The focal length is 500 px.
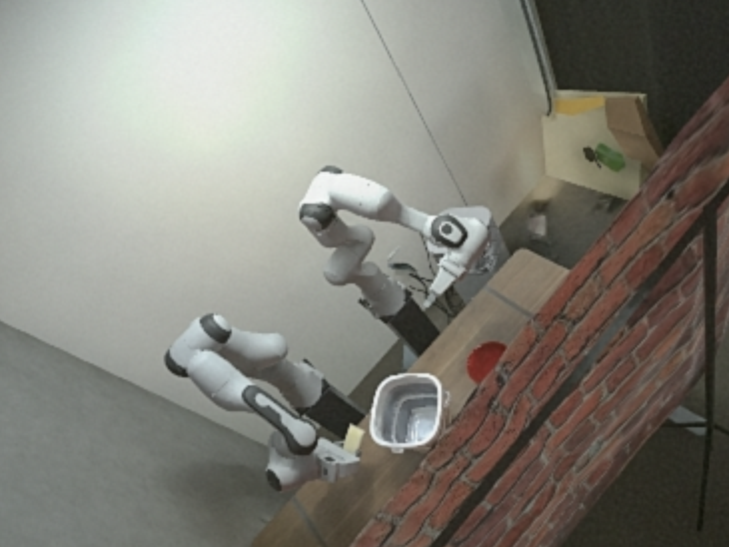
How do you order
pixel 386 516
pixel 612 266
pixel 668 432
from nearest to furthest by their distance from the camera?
pixel 386 516
pixel 612 266
pixel 668 432

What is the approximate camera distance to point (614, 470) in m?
1.306

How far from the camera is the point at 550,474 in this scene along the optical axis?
3.515 feet

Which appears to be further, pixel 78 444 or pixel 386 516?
pixel 78 444

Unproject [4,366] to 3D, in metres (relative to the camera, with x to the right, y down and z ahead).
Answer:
(-1.124, 0.296, 1.584)

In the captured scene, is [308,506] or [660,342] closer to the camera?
[660,342]

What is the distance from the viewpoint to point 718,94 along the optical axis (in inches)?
32.00

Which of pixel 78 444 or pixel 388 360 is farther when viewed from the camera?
pixel 388 360

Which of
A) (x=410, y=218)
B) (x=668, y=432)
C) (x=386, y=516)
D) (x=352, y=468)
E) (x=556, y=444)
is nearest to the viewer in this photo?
(x=386, y=516)

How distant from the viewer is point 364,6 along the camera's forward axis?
210.6 centimetres

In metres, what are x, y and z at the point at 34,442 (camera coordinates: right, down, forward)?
(-0.907, 0.470, 1.382)

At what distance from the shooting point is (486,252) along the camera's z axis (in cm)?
245.8

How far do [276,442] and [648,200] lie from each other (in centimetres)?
111.6

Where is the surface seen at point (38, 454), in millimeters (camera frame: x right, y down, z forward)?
(-877, 492, 1352)

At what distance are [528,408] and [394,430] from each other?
78.4cm

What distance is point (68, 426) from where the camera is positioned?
1.562 metres

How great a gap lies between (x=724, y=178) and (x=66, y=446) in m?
1.770

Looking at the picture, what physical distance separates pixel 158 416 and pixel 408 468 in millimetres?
1116

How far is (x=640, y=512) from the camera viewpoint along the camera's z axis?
1.935 m

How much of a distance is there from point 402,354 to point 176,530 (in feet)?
5.586

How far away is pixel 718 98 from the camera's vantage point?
0.817 metres

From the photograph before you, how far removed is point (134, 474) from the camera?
5.257 feet

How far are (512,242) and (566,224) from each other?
0.324m
